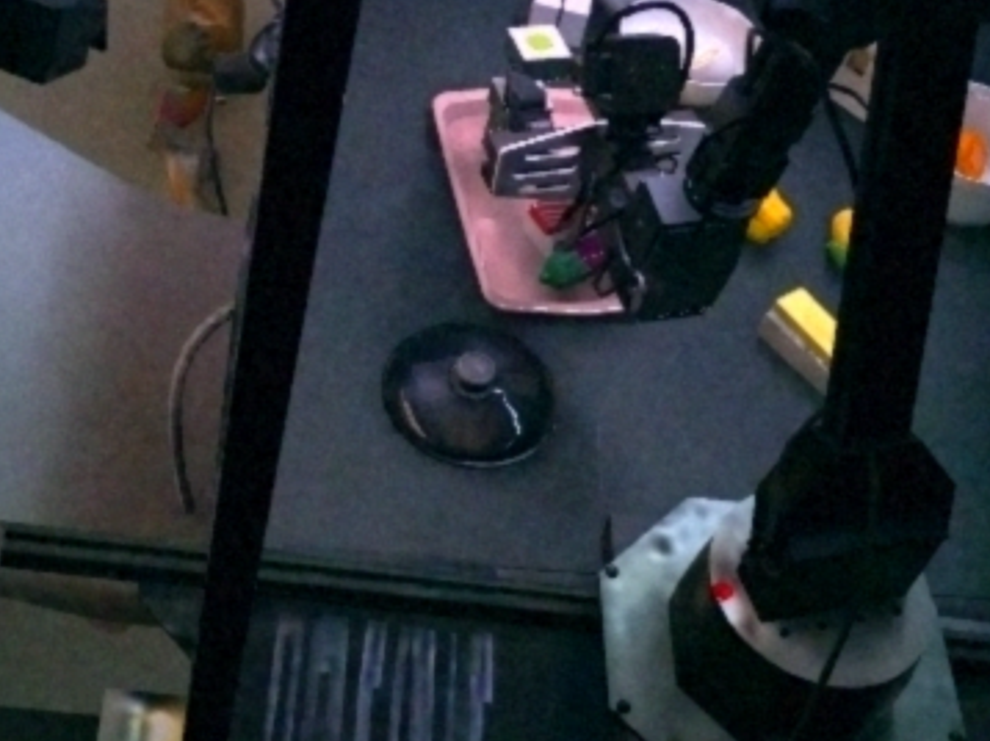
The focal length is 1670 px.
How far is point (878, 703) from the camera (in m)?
0.878
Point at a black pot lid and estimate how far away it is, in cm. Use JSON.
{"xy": [471, 388], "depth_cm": 107.9}
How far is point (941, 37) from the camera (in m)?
0.751
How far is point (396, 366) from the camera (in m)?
1.101
